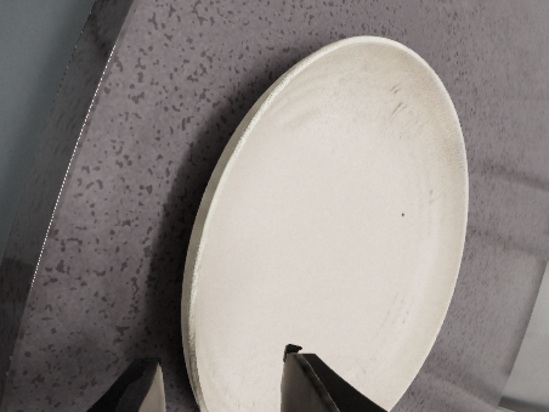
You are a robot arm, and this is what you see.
How far must the fingertips go to be at the round plate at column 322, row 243?
=> The fingertips are 11.2 cm from the round plate.
Lining up with the surface at column 431, row 225 — what's the left/right and up/down move for the gripper?
=> Adjust 12.8 cm right and 0.8 cm up.
